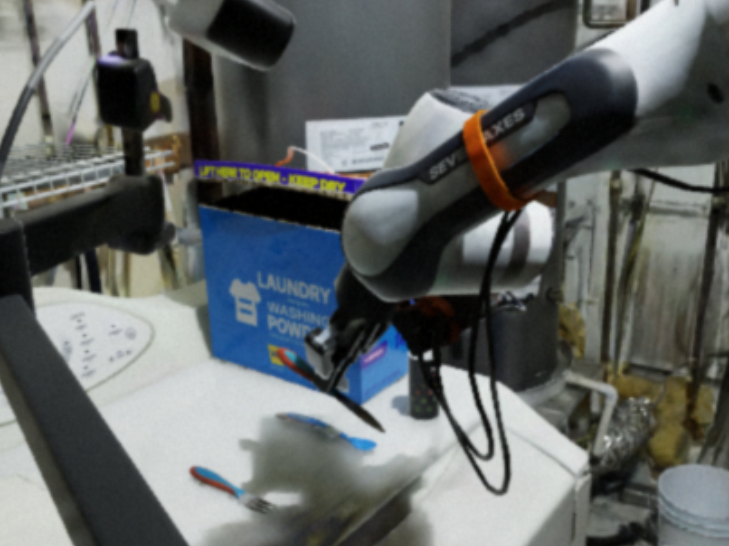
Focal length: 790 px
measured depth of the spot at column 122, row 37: 42.1 cm
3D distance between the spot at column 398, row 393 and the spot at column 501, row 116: 65.8 cm
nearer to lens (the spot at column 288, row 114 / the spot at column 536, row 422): the spot at column 536, row 422
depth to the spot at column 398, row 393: 110.8 cm
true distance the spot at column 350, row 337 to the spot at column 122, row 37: 43.9 cm
